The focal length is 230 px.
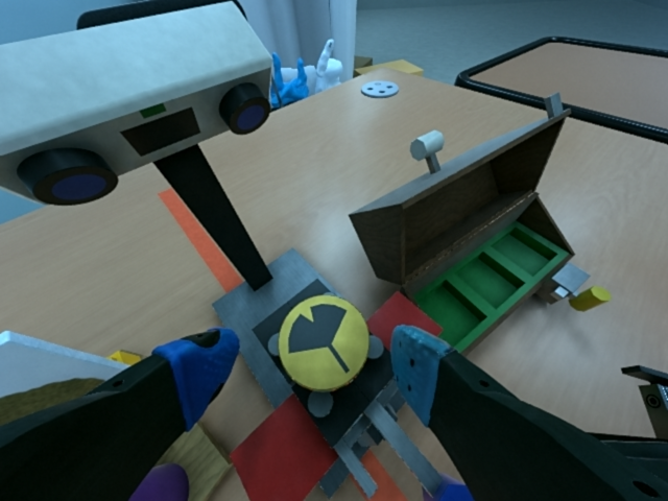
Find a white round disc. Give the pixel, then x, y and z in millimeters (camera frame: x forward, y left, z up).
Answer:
(366, 89), at (505, -74, 361)

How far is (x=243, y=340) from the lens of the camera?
193 millimetres

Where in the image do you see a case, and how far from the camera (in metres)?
(514, 259), 0.231 metres

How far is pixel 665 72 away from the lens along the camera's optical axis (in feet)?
1.628

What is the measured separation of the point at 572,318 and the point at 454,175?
0.189 metres

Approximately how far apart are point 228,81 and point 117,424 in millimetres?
114

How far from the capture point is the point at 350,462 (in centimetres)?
10.2

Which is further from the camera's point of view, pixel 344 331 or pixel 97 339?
pixel 97 339

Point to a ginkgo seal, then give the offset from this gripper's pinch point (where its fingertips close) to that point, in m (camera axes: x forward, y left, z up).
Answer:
(324,330), offset (0.003, -0.004, 0.001)

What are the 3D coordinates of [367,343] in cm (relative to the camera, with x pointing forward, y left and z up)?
(9.6, -1.4, -4.0)

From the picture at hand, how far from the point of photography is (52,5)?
691 mm

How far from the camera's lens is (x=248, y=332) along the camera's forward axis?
0.196 meters

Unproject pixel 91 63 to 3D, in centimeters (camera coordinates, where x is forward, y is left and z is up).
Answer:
(7.1, 7.6, 5.9)

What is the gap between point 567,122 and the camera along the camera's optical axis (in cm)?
39.2

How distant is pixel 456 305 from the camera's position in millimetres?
206

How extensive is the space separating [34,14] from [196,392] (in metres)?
1.249

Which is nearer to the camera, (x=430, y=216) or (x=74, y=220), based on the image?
(x=430, y=216)

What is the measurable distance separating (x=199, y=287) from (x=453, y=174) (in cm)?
25.3

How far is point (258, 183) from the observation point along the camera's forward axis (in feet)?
1.108

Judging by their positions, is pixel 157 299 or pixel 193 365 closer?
pixel 193 365
